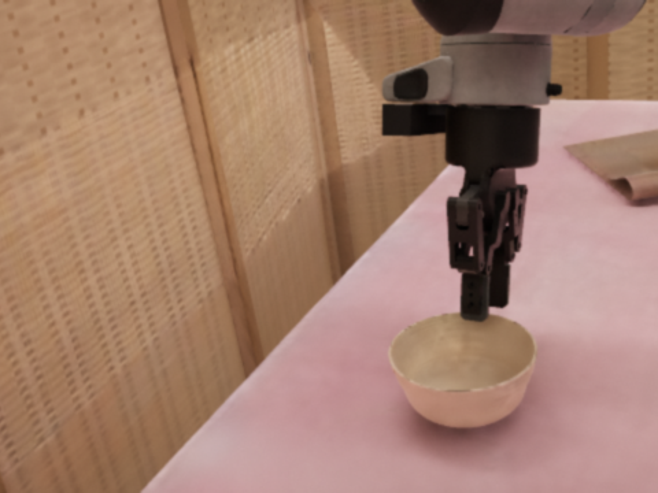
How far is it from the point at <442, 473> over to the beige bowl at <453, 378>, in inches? About 4.3 inches
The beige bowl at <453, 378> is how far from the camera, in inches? About 30.4 inches
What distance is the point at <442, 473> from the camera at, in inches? About 26.8 inches
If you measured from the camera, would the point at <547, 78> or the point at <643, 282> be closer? The point at <547, 78>
